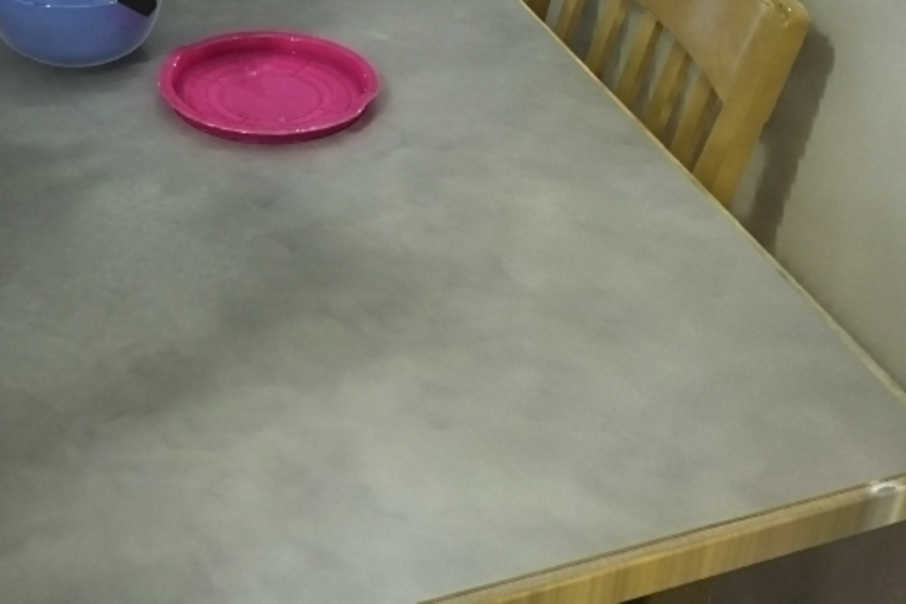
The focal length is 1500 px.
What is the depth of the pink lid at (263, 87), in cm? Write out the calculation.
Actual span ≈ 17.4 cm
Edge pixels: (159, 87), (378, 87)
Span in the image = 378 − 159 = 219 px
Depth = focal length × actual span / span in the image = 1500 × 17.4 / 219 = 119.2 cm
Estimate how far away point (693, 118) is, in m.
1.283
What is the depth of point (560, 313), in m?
1.030
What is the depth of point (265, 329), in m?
0.977
